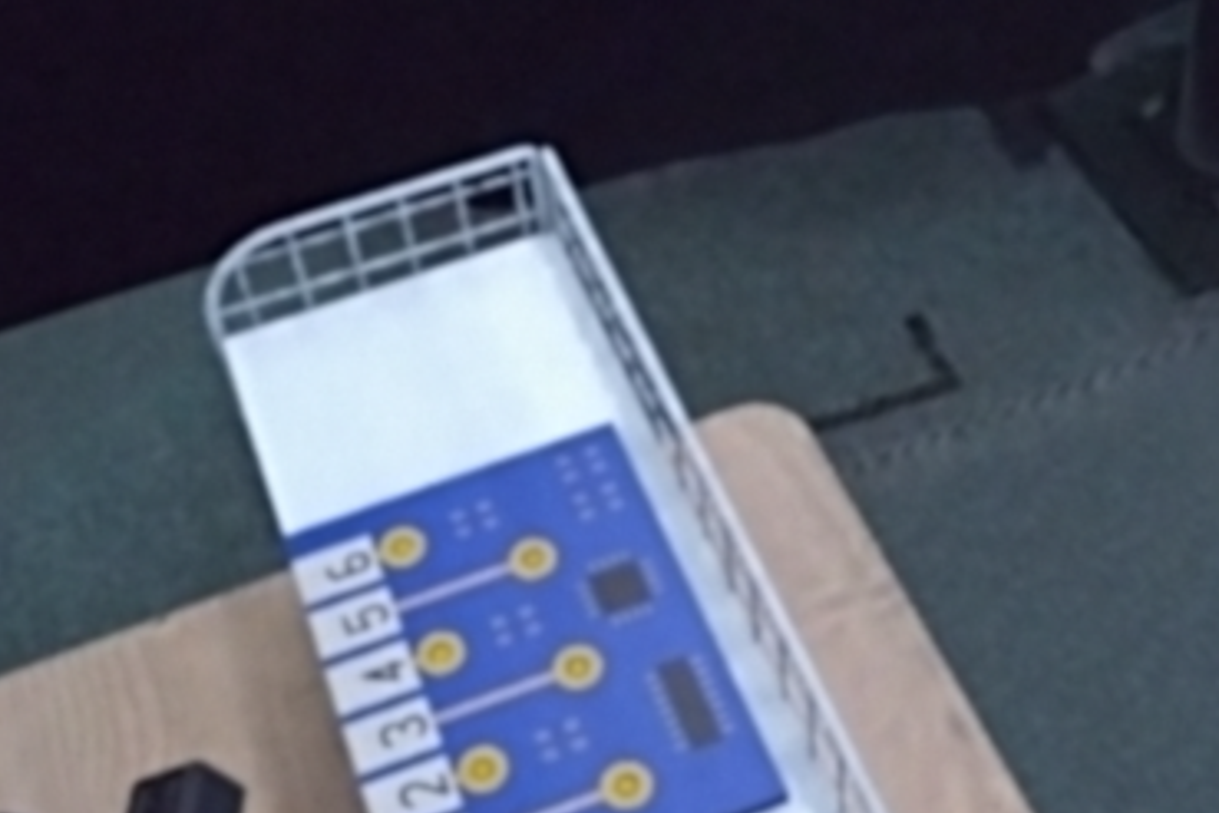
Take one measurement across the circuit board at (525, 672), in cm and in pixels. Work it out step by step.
True size ~ 13.8 cm
Opposite edges: (347, 742), (699, 606)
Size in the image = sqrt((699 - 347)**2 + (742 - 606)**2) = 377 px
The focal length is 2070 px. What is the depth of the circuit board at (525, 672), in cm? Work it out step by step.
Distance = focal length * true size / size in the image = 2070 * 13.8 / 377 = 75.8 cm
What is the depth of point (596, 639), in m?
0.762
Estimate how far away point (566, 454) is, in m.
0.822
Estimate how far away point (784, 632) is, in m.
0.704
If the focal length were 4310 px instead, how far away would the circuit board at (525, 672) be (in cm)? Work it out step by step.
Distance = focal length * true size / size in the image = 4310 * 13.8 / 377 = 157.8 cm
